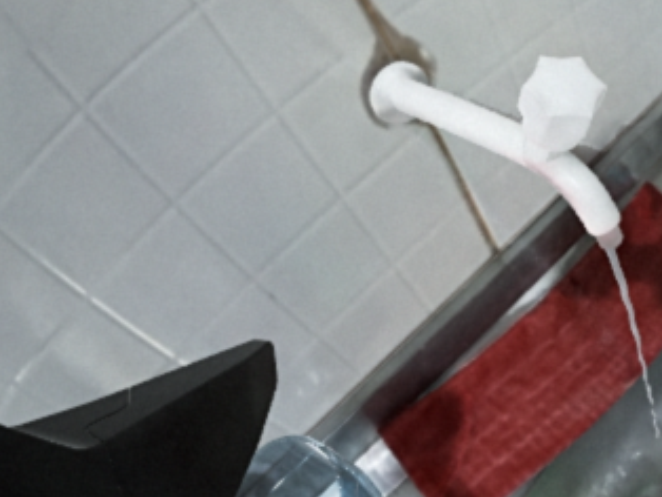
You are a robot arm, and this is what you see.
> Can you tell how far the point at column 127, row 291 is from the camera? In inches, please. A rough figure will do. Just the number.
11
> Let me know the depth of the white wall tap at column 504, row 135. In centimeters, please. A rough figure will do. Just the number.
22
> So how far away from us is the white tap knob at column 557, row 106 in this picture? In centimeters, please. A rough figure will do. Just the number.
16
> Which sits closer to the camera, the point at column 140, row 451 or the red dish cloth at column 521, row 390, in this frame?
point at column 140, row 451
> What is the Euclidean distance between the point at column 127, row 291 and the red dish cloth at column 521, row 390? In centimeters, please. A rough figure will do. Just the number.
29
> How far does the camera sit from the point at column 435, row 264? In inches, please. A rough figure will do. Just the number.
15
